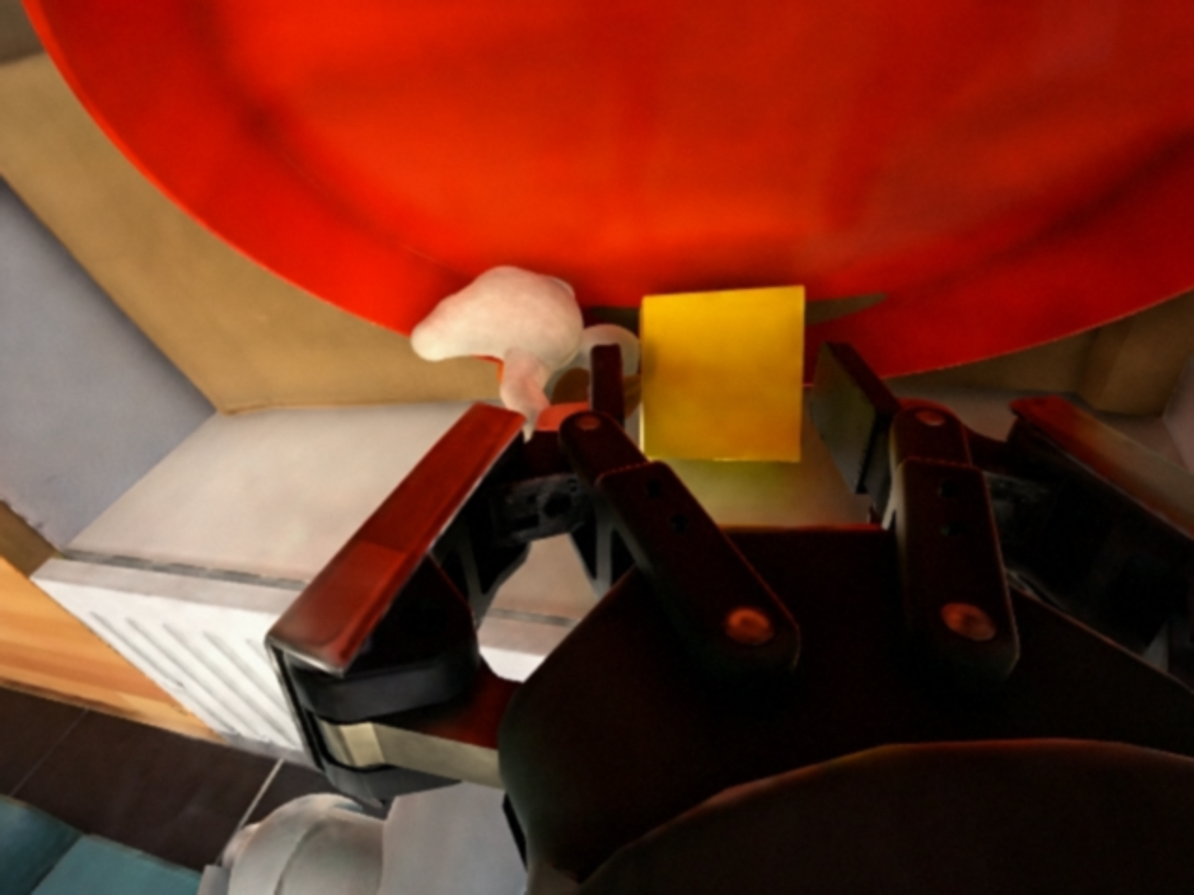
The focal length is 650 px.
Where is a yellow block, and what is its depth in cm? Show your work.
Location: (752, 345)
Edge pixels: (721, 290), (721, 460)
Size in pixels = 460 - 290 = 170 px
True size: about 4.1 cm
Distance = focal length * true size / size in pixels = 650 * 4.1 / 170 = 15.7 cm
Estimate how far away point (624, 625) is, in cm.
8.4
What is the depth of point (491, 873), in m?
0.154
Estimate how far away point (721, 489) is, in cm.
17.6
